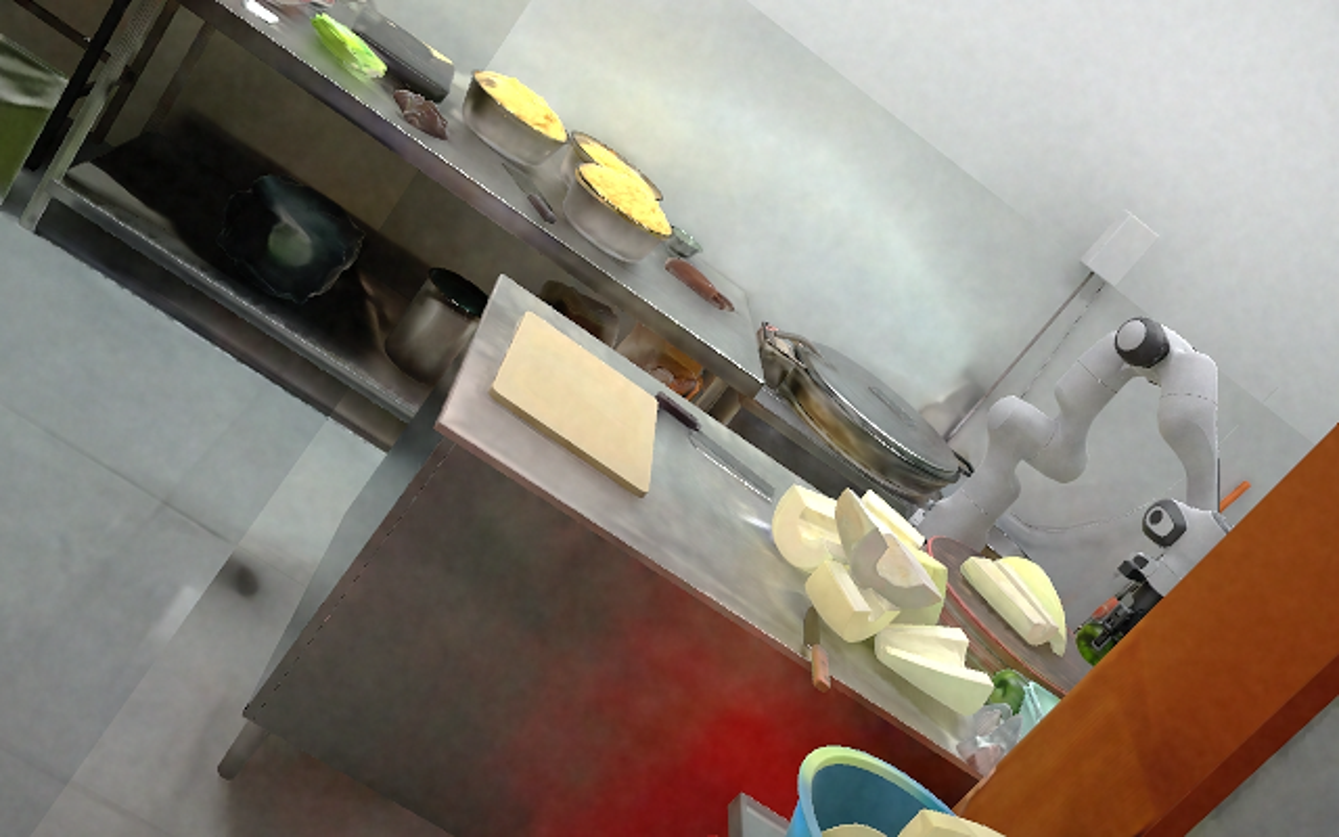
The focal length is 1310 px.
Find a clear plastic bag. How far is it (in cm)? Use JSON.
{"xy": [1007, 729], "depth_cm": 220.5}
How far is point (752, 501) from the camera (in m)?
2.518
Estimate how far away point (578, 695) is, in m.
2.130
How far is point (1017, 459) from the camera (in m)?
2.891
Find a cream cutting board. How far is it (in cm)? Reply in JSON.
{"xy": [599, 434], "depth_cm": 224.7}
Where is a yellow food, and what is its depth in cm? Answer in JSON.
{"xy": [605, 185], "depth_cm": 334.4}
